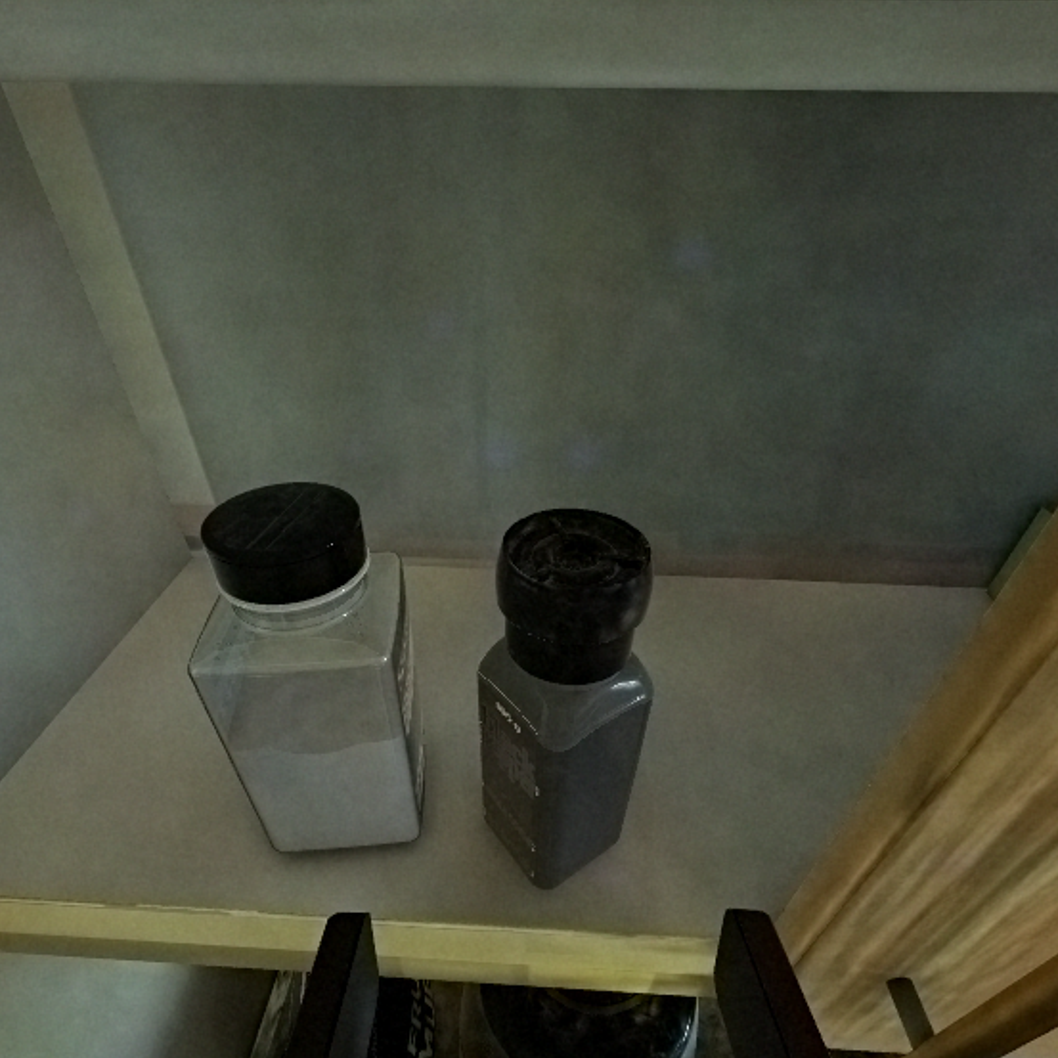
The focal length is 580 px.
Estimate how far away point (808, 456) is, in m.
0.398
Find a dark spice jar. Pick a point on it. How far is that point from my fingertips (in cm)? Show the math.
Where the fingertips would meet: at (542, 922), depth: about 10.9 cm
Dark spice jar: at (563, 798), depth: about 22.0 cm
Ahead = object depth - fingertip depth = 22.0 - 10.9 = 11.1 cm
Right of the fingertips: about 1.4 cm
Down from the fingertips: about 1.5 cm
Distance = sqrt(ahead^2 + right^2 + down^2) = sqrt(11.1^2 + 1.4^2 + 1.5^2) = 11.3 cm
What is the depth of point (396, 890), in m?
0.269
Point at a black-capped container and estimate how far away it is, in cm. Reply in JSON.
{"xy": [276, 668], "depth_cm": 20.4}
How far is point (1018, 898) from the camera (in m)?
0.180
